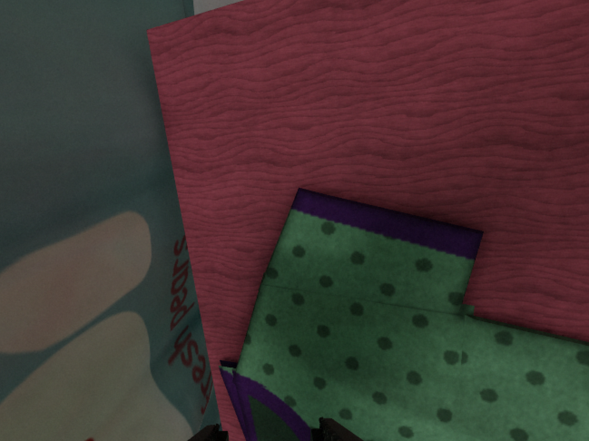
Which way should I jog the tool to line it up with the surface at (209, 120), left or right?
Left
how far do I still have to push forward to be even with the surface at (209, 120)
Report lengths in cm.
Roughly 6.1 cm
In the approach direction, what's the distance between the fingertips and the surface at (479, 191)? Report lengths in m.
Roughly 0.024 m
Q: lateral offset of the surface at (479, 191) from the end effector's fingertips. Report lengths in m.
0.110 m right
